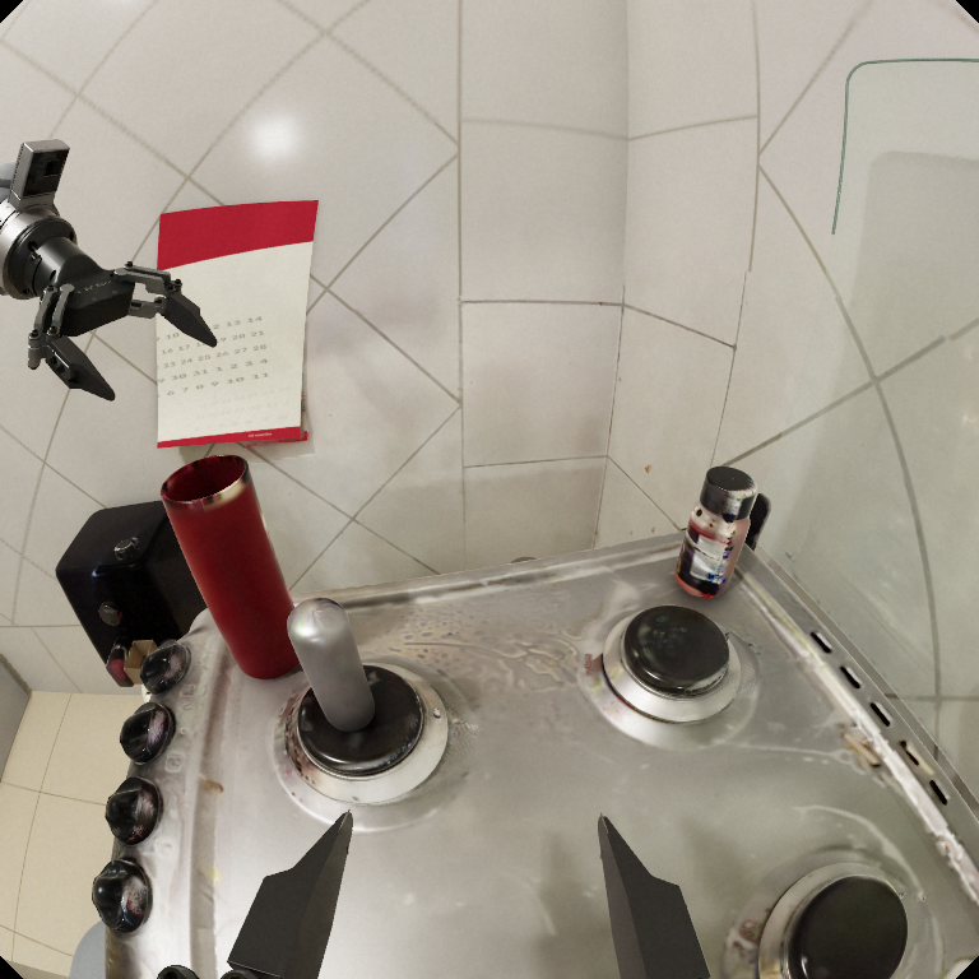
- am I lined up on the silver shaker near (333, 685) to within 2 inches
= No.
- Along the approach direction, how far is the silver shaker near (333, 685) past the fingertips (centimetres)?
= 9.1
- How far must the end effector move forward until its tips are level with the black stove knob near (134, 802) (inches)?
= 1.8
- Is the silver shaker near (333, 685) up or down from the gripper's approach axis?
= down
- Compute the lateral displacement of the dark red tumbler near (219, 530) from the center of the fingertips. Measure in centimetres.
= 14.2 to the left
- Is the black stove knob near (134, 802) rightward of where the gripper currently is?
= No.
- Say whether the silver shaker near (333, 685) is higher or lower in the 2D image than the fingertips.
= Higher.
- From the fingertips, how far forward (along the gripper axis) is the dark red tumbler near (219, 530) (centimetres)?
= 12.4
